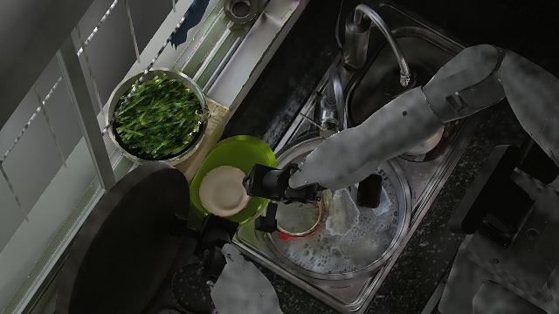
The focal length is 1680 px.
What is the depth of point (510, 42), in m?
3.91
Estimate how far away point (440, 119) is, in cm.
336.6
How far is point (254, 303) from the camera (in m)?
3.34
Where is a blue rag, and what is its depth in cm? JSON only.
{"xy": [182, 31], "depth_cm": 347.5}
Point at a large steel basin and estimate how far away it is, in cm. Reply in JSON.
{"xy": [349, 256], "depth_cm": 378.9}
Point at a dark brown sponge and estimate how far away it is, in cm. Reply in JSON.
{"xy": [372, 197], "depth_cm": 381.7}
